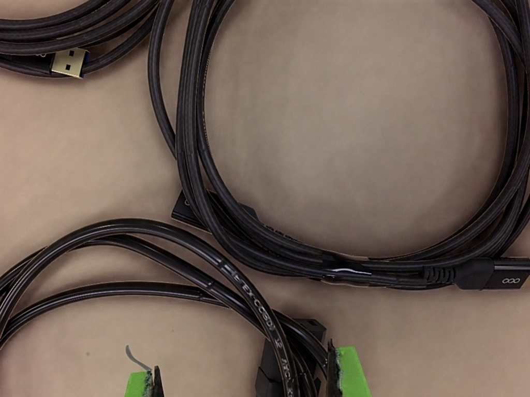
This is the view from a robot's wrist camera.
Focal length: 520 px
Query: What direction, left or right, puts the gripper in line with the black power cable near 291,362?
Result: Right
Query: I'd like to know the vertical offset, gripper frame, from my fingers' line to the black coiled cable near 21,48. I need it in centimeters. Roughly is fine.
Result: 9 cm up
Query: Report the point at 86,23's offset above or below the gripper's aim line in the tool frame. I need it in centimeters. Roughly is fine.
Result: 10 cm up
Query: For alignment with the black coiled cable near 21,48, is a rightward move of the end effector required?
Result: No
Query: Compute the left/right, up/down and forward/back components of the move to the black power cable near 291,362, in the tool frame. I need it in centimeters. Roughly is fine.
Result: 2 cm to the right, 2 cm down, 4 cm forward
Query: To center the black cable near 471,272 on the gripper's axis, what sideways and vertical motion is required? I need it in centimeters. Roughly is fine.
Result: 9 cm to the right, 1 cm up
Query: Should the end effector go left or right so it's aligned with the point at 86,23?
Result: Left
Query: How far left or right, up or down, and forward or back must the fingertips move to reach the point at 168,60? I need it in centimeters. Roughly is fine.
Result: 3 cm to the left, 9 cm up, 11 cm forward
